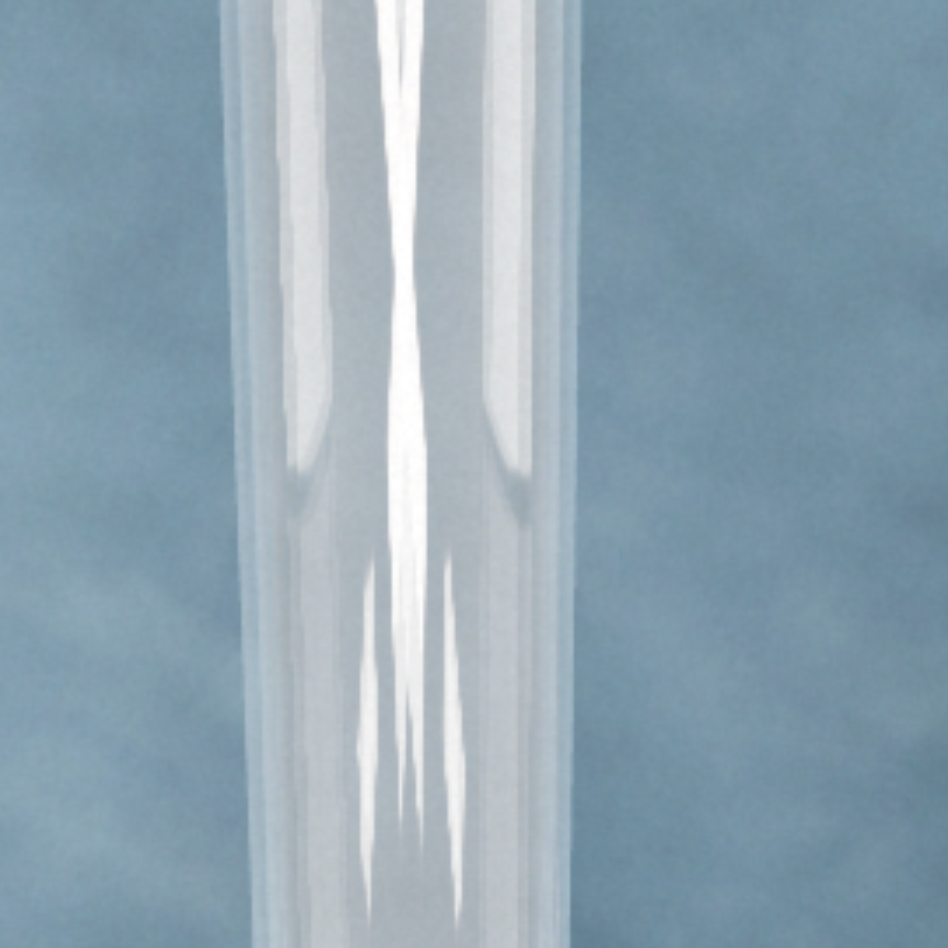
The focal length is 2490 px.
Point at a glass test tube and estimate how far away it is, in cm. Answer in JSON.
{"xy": [341, 57], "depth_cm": 12.7}
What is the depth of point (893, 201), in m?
0.15
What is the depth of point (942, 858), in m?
0.16
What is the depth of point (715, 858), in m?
0.16
